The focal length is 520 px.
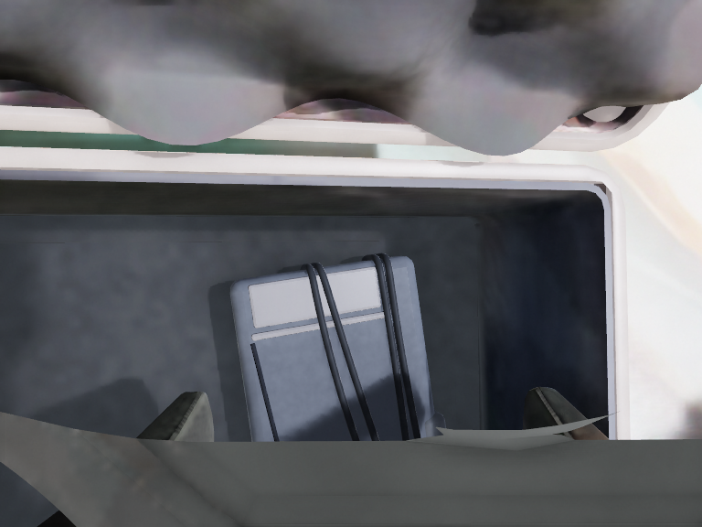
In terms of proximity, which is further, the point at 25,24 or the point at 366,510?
the point at 25,24

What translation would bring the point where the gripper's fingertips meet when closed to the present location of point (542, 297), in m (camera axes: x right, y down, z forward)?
(0.043, -0.022, 0.014)

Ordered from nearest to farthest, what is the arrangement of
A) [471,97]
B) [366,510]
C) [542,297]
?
1. [366,510]
2. [471,97]
3. [542,297]

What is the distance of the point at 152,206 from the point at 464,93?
0.072 meters

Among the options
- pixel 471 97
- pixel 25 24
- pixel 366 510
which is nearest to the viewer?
pixel 366 510

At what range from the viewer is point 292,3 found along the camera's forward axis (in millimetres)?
68

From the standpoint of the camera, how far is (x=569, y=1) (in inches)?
3.05

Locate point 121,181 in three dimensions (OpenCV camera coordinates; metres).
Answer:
(-0.037, -0.013, 0.083)

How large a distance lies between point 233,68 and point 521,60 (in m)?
0.048

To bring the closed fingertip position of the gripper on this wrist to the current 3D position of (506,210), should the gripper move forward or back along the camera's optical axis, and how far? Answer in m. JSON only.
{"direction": "forward", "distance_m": 0.025}

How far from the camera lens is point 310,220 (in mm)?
147

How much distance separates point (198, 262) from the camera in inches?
5.57

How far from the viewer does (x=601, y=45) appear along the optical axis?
0.082 metres

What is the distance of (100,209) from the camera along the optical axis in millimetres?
119

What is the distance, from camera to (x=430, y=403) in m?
0.141

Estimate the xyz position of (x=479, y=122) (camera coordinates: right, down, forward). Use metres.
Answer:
(0.022, -0.024, 0.087)

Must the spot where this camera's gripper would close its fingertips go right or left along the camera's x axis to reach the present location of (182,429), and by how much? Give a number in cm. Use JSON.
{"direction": "left", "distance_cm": 3.3}

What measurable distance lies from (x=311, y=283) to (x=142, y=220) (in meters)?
0.048

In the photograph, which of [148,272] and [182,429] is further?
[148,272]

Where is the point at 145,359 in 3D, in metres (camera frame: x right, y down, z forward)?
(-0.055, 0.026, 0.138)

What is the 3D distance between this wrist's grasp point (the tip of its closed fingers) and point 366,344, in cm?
2.8

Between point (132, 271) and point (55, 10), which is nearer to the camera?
point (55, 10)

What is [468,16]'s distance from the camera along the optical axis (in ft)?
0.249

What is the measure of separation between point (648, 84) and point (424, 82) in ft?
0.118

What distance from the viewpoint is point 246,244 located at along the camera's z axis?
144mm

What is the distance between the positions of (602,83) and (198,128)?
0.066 meters
